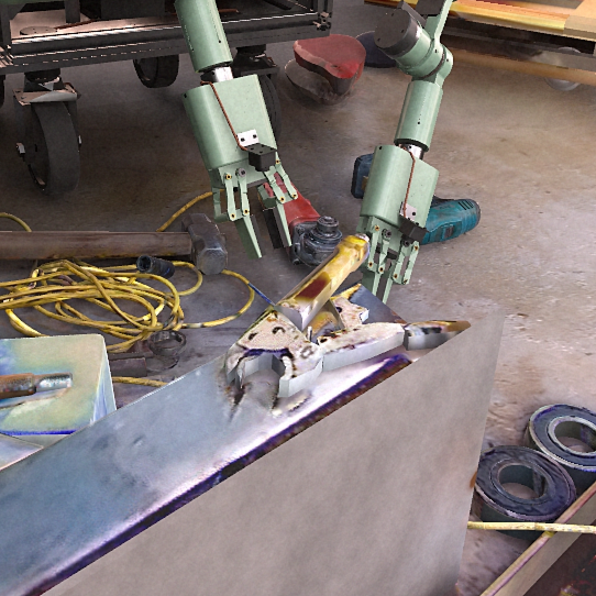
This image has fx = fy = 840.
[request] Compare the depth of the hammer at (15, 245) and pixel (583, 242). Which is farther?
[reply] pixel (583, 242)
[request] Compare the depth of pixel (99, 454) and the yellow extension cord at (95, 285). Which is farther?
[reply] the yellow extension cord at (95, 285)
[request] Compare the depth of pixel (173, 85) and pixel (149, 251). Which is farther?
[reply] pixel (173, 85)
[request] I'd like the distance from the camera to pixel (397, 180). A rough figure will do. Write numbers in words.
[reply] one hundred four centimetres
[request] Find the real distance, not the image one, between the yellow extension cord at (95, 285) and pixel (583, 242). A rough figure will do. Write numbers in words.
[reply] seventy-two centimetres
